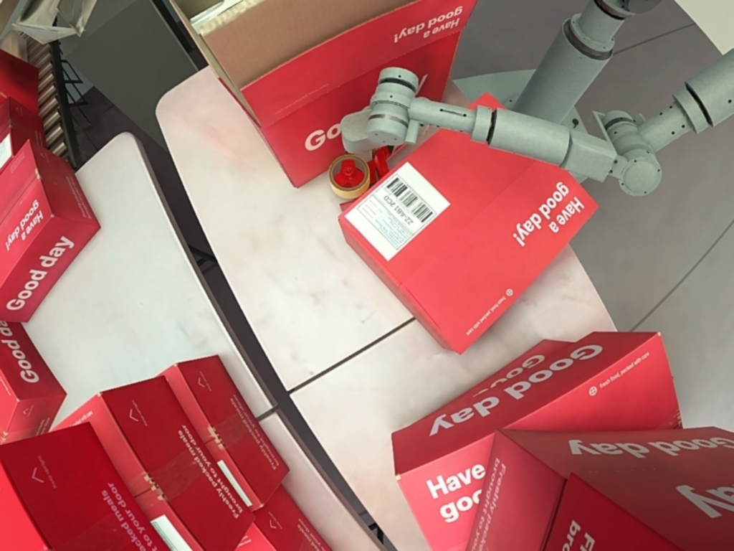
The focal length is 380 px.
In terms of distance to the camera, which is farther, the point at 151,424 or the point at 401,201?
the point at 401,201

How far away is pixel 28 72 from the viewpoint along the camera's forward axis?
35.50 inches

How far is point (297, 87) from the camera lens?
0.49 meters

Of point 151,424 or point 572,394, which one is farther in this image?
point 151,424

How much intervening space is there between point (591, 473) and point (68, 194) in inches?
46.63

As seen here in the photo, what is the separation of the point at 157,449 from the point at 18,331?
79.8 cm

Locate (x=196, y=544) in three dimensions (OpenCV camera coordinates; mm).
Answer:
(-238, 375, 402)

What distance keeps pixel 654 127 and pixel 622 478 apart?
1.465 feet

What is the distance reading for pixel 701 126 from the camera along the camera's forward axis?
342 millimetres

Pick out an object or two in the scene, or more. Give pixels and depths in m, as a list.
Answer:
- red cardboard box (417,222): 0.648 m

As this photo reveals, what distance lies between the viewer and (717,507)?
0.442 feet

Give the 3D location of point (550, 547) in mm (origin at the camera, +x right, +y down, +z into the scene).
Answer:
(142, 210, 217)

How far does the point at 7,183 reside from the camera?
693mm

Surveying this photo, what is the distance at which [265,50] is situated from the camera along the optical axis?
1.228ft

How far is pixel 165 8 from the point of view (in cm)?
141.1

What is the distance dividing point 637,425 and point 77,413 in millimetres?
811

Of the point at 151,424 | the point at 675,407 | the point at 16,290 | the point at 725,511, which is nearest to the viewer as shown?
the point at 725,511

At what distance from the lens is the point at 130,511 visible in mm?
384
